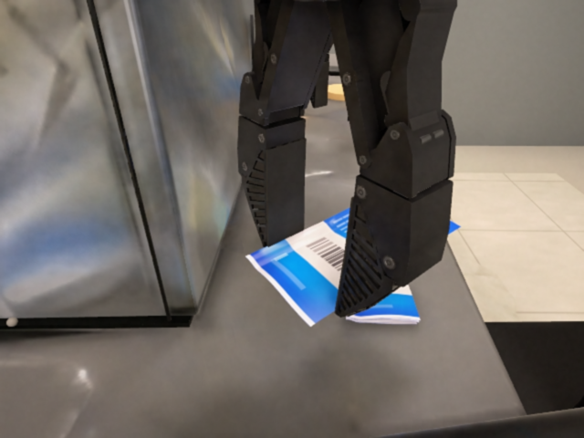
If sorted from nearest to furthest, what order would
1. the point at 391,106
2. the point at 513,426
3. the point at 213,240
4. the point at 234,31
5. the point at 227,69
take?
the point at 391,106 < the point at 513,426 < the point at 213,240 < the point at 227,69 < the point at 234,31

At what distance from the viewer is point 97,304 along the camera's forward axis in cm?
26.8

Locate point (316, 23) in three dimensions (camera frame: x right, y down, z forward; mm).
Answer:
(9, -75, 135)

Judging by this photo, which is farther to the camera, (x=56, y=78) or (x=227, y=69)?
(x=227, y=69)

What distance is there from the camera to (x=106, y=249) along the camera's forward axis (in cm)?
23.8

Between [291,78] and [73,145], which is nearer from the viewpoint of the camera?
[291,78]

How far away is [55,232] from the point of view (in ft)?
0.75

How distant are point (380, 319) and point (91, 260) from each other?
216 millimetres

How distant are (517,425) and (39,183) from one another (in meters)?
0.27

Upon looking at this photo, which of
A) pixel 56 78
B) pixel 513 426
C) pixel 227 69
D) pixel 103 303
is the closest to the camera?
pixel 513 426

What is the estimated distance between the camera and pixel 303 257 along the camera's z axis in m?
0.20

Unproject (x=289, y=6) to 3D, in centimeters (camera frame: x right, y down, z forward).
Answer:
(-0.1, -7.4, 12.4)

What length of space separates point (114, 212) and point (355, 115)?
0.558 feet

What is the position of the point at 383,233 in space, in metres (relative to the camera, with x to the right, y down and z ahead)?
(0.033, 0.005, 0.127)

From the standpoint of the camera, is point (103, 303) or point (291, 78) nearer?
point (291, 78)

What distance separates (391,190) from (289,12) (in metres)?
0.07

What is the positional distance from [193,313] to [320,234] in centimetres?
12.8

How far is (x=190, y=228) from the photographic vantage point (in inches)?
9.89

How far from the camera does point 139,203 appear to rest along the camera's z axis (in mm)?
211

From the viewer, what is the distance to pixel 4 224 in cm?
22.5

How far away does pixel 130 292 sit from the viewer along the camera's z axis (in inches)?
10.27

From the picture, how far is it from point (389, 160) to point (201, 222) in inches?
7.65

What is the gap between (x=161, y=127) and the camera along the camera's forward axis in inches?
7.65
